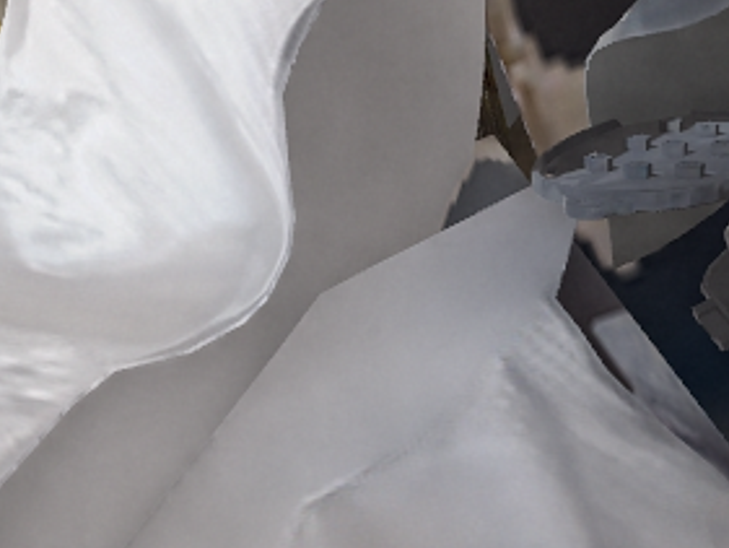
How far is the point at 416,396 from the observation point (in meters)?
0.22

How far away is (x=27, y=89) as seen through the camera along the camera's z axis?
205 millimetres

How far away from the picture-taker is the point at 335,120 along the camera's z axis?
0.882ft

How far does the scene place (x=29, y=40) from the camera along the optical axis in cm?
20.5

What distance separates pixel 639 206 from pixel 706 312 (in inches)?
3.26

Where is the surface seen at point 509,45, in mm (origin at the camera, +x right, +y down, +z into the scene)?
(44, -69, 316)

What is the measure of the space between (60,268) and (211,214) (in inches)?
1.14

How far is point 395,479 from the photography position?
0.666ft

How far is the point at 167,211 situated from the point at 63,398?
4.7cm

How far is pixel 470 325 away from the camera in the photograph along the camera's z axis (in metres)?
0.23

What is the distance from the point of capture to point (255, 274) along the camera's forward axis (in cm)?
19.8

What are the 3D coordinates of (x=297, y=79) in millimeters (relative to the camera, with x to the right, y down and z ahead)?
(-16, -48, 262)

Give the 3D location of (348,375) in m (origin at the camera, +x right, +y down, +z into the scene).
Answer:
(-0.003, 0.021, 0.223)

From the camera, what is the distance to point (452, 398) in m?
0.21

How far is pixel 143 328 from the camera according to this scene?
18.7 cm
